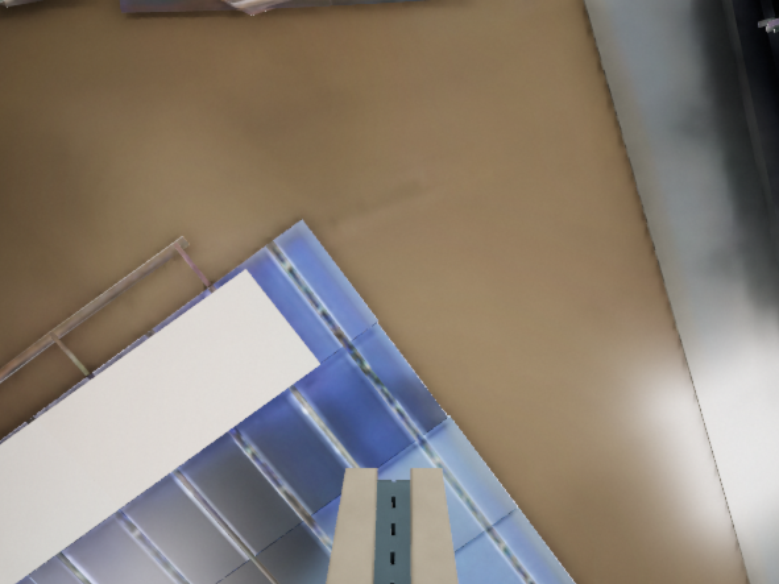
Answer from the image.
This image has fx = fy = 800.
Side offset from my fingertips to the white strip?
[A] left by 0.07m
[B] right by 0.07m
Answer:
A
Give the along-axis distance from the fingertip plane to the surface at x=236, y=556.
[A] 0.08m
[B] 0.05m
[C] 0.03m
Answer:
B
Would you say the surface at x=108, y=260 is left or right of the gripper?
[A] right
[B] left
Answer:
B
